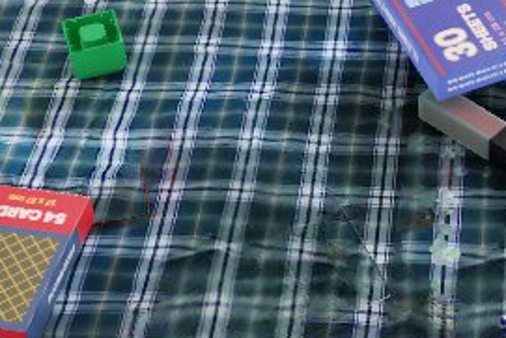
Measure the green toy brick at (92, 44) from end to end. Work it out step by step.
True size: about 3.2 cm
Opposite edges: (67, 51), (121, 38)
Size in pixels = sqrt((121 - 67)^2 + (51 - 38)^2) = 56 px
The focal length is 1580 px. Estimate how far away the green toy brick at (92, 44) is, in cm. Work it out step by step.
Distance = focal length * true size / size in pixels = 1580 * 3.2 / 56 = 90.3 cm
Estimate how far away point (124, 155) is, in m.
0.891
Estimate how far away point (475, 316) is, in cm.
80.3
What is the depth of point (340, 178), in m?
0.877
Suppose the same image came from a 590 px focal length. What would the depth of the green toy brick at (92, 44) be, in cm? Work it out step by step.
Distance = focal length * true size / size in pixels = 590 * 3.2 / 56 = 33.7 cm
